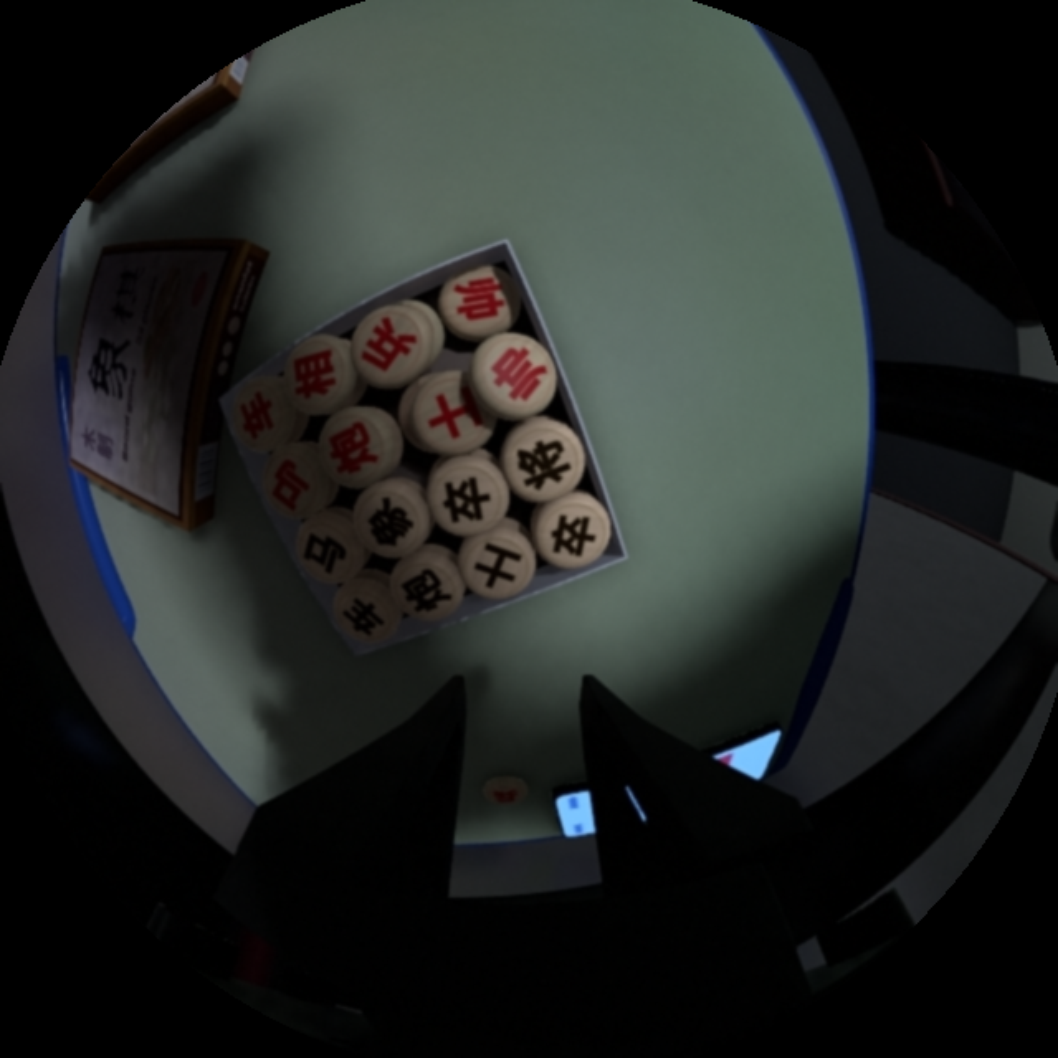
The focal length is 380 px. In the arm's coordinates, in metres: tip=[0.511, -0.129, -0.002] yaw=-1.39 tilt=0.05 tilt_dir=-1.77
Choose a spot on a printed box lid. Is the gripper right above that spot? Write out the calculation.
Printed box lid: at (144, 336)
Where the gripper would land: (516, 611)
Gap right in the image ~ -0.153 m
Gap up in the image ~ 0.127 m
Image right, in the arm's axes = (cos(yaw), sin(yaw)) = (cos(-1.39), sin(-1.39)) = (0.180, -0.984)
Image up, in the arm's axes = (-sin(yaw), cos(yaw)) = (0.984, 0.180)
Move = gap right * image right + gap up * image up = -0.153 * (0.180, -0.984) + 0.127 * (0.984, 0.180) = (0.097, 0.173) m
Goal = tip + move = (0.511, -0.129) + (0.097, 0.173) = (0.608, 0.044) m
Distance to move = sqrt(0.097**2 + 0.173**2) = 0.198 m
Lined up (within 0.02 m)? 0.198 >= 0.02, so no
